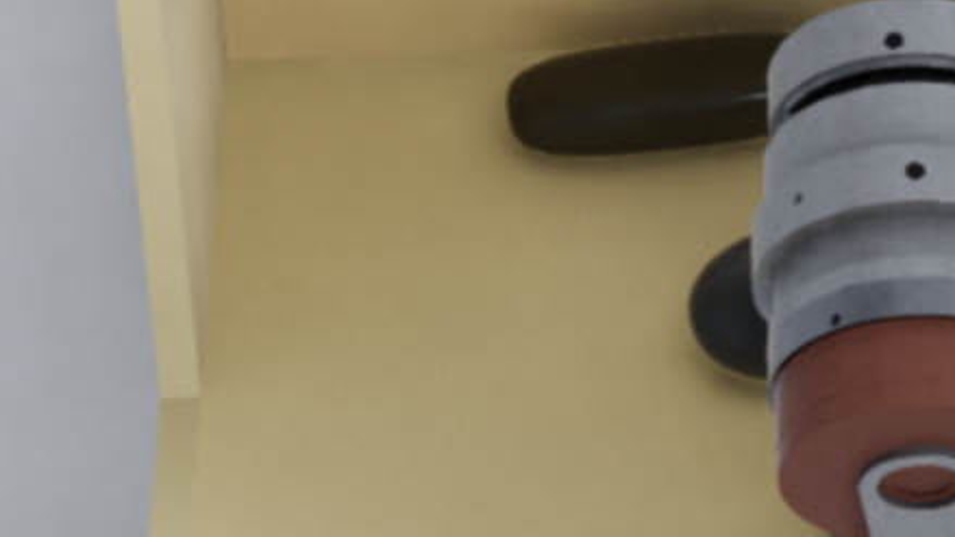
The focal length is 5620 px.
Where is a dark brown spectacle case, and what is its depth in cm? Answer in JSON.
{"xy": [729, 75], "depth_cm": 265.2}
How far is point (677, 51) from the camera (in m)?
2.67
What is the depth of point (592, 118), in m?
2.64
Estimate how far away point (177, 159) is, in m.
2.46
